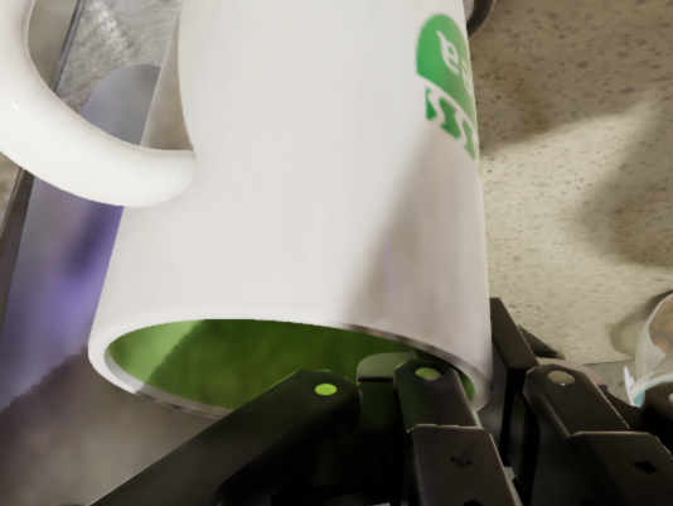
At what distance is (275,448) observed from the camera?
0.345 ft

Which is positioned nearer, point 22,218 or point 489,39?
point 22,218

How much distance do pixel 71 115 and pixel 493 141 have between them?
0.298 metres

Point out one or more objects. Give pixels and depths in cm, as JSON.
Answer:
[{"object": "white mug", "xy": [356, 206], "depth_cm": 12.3}]

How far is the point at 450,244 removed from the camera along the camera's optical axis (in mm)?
132

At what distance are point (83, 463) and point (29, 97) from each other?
0.410 feet

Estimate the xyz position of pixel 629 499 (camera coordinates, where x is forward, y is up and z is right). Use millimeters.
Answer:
(91, -30, 36)

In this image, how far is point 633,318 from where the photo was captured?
0.592 meters

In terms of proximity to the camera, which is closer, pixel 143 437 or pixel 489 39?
pixel 143 437

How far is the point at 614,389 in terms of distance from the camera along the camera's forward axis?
0.684 meters

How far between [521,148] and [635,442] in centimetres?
29.6

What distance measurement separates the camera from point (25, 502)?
181mm

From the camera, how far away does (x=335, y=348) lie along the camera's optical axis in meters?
0.193

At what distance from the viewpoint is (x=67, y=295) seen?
202 millimetres

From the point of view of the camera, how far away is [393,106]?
13.6 cm

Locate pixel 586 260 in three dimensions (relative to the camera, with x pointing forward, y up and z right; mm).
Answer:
(500, -5, 175)

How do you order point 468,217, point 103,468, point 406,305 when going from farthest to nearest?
point 103,468 → point 468,217 → point 406,305

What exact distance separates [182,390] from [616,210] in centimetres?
33.6
